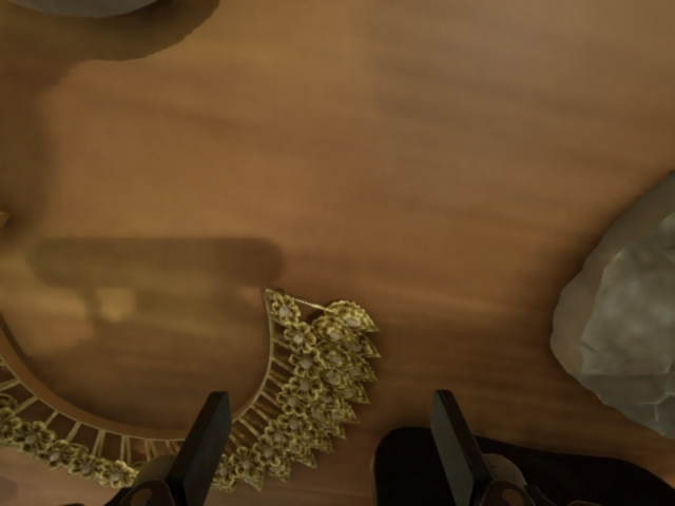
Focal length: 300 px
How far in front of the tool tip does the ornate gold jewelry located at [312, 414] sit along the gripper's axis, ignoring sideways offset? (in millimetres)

48 mm.

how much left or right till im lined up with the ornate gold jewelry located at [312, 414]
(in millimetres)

14 mm to the left.

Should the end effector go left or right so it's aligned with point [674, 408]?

Right.

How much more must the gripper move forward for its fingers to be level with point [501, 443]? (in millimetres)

58 mm.

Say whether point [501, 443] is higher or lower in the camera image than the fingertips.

Lower.

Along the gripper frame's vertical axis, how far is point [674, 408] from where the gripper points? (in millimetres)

49 mm down.

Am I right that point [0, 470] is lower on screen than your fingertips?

Yes.

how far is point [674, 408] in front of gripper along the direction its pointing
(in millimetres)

34 mm.

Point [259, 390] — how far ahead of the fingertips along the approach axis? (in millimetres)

45 mm.

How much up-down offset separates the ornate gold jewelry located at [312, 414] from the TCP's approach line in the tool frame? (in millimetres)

70 mm down.

